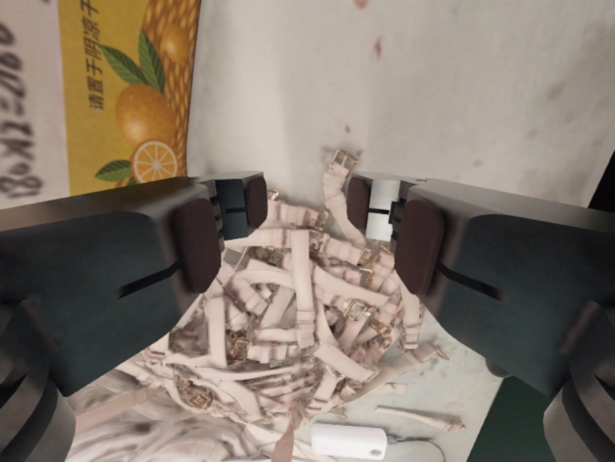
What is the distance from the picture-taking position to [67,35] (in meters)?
0.114

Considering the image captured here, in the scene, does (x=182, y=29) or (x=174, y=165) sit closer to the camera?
(x=182, y=29)

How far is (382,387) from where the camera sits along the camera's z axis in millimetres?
294

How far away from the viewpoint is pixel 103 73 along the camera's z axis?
136 mm

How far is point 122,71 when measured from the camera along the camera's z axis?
146 millimetres

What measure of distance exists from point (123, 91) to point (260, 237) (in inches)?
6.29

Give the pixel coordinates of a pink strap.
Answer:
[299, 256]

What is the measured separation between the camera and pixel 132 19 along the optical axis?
0.458ft

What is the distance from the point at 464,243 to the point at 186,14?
26.3cm

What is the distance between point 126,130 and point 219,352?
0.240 metres

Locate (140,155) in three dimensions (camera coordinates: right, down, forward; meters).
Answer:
(-0.152, -0.069, 0.183)

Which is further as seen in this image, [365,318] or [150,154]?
[365,318]

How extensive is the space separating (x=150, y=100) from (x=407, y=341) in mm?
390

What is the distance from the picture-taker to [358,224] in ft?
0.394

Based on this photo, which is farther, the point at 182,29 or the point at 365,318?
the point at 365,318

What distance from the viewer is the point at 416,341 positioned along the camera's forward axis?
0.272 m

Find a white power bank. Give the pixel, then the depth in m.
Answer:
(344, 440), 0.392 m

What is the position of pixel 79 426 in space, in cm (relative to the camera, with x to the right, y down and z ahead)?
(-28.8, 24.7, 25.4)

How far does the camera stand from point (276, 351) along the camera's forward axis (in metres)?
0.250
